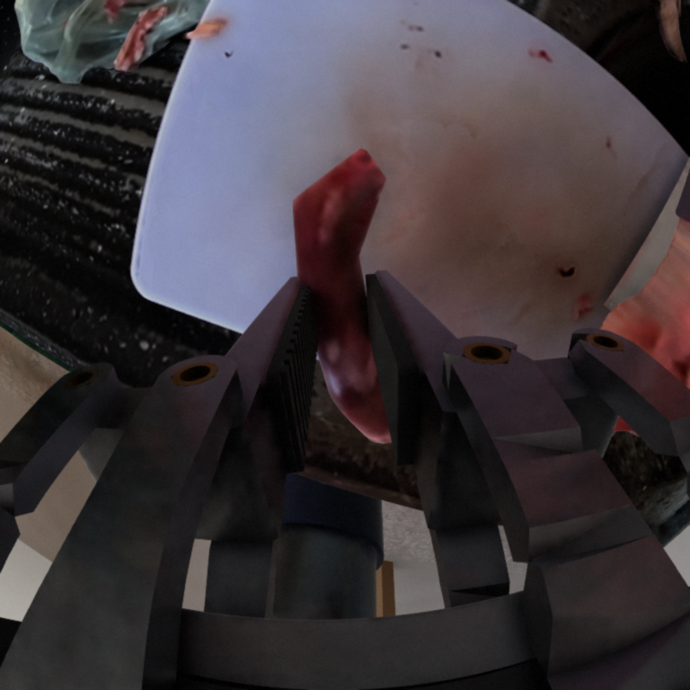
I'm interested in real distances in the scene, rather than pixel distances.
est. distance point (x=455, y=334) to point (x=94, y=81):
29.9 centimetres
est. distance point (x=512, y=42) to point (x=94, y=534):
19.3 centimetres
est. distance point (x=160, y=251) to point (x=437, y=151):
13.7 centimetres
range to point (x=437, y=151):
12.9 centimetres
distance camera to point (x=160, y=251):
15.1 centimetres
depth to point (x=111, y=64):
14.9 centimetres
